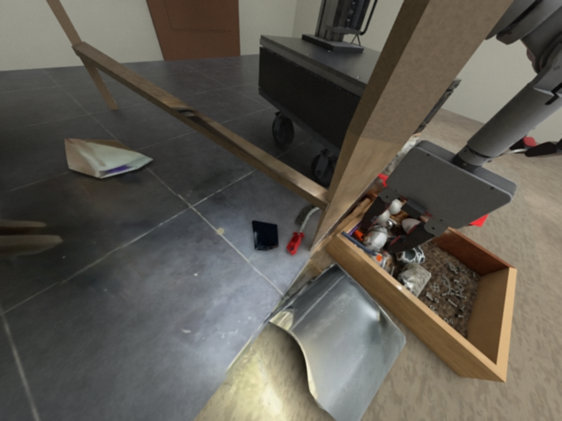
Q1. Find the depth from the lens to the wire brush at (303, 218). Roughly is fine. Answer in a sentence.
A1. Looking through the camera, the wire brush at (303, 218) is about 61 cm away.

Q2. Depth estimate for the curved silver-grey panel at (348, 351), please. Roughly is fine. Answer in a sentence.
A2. Along the camera's viewing axis, the curved silver-grey panel at (348, 351) is 36 cm out.

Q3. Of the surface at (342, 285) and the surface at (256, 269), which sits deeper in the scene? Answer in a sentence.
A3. Of the surface at (342, 285) and the surface at (256, 269), the camera is farther from the surface at (256, 269).

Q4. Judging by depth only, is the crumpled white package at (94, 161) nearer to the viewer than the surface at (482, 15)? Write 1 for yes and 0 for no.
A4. 0

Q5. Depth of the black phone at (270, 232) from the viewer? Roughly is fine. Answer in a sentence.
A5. The black phone at (270, 232) appears at a camera distance of 57 cm.

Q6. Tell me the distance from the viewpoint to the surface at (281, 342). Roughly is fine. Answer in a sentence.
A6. The picture puts the surface at (281, 342) at a depth of 42 cm.

